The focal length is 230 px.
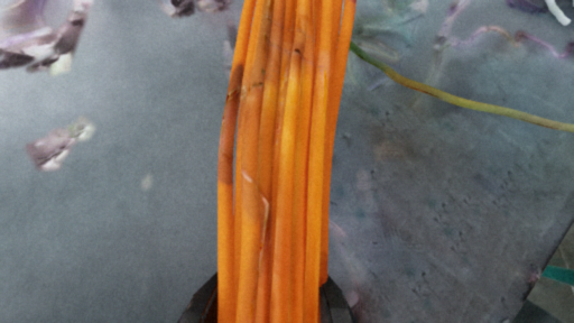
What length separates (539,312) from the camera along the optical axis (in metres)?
0.285

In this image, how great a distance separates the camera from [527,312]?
0.289 meters

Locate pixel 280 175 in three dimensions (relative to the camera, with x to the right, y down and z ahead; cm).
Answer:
(-0.3, 0.6, 10.2)

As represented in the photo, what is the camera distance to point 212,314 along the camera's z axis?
0.304 feet

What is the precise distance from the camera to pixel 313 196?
0.105 m

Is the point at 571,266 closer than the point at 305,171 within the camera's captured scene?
No

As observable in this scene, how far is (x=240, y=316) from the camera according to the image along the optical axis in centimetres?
8.4

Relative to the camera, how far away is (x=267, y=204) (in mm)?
101

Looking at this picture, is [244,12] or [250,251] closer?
[250,251]

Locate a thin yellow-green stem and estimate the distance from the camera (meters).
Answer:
[482,105], 0.191 meters

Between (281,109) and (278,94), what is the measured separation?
0.43 inches

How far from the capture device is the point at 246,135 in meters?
0.107

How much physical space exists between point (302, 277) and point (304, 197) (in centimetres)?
3.2

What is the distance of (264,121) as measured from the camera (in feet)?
0.380

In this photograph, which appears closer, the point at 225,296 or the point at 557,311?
the point at 225,296

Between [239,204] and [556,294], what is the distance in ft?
4.287

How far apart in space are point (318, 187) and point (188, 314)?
2.77 inches

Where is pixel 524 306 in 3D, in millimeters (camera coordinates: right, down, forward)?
(305, 186, 296)
